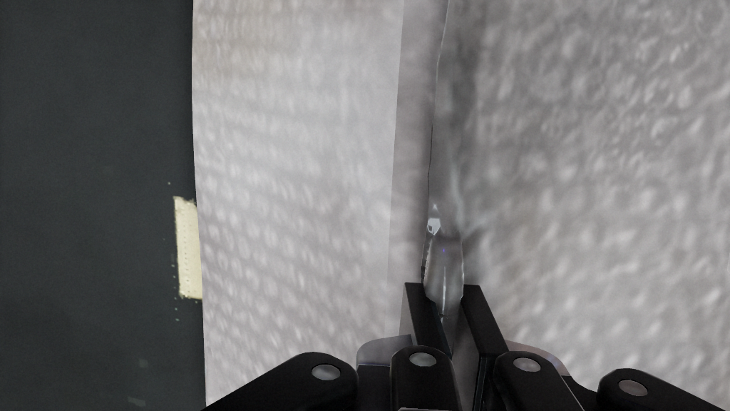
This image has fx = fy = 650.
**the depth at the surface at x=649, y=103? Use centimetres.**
17.7

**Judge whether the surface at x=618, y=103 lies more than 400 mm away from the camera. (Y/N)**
N

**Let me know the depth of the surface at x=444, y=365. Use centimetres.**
12.1

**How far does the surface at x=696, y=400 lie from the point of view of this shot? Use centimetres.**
11.6

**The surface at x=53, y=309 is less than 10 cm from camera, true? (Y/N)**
N

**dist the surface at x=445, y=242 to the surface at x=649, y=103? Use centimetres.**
7.1

